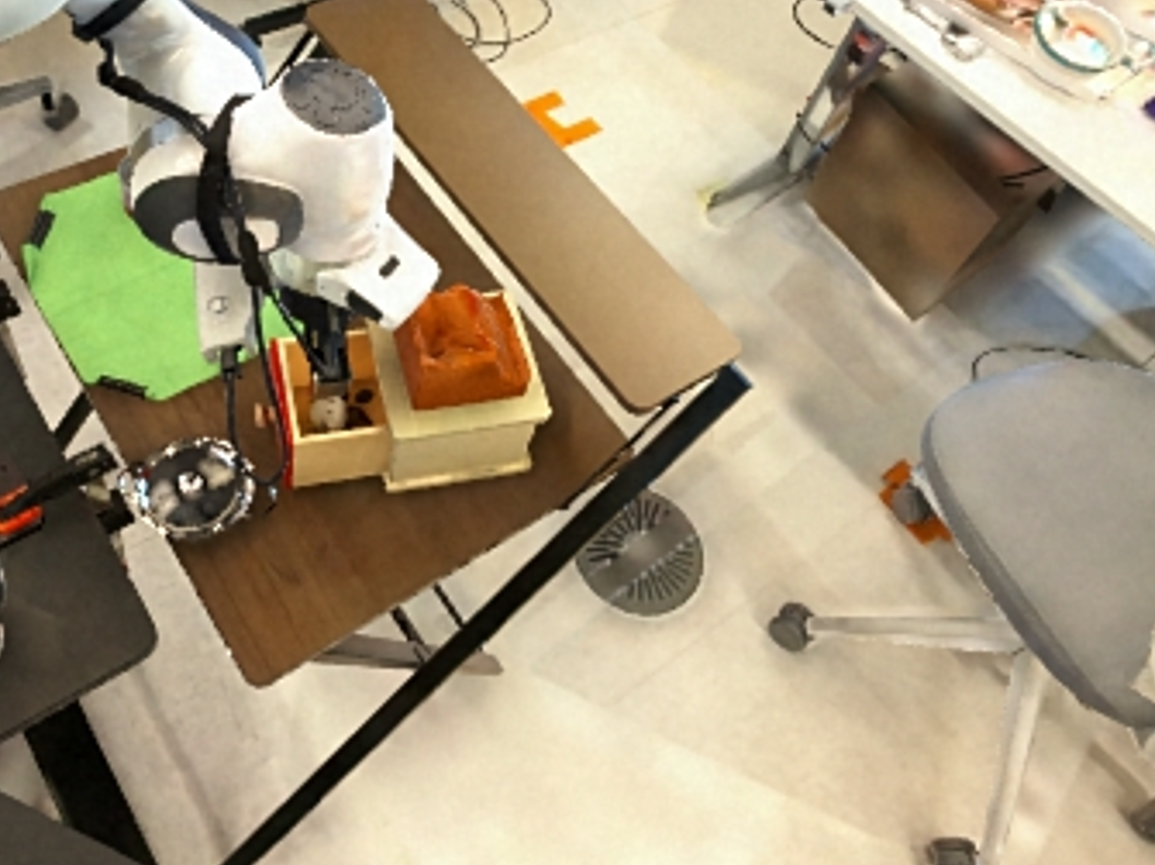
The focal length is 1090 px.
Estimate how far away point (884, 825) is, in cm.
163.5
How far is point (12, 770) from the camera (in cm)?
149.7
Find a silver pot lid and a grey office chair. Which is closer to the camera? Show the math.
Silver pot lid: pixel (205, 497), depth ≈ 99.4 cm
Grey office chair: pixel (1070, 542), depth ≈ 141.1 cm
Compare the depths: 99.4 < 141.1
Answer: silver pot lid
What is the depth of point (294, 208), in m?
0.72
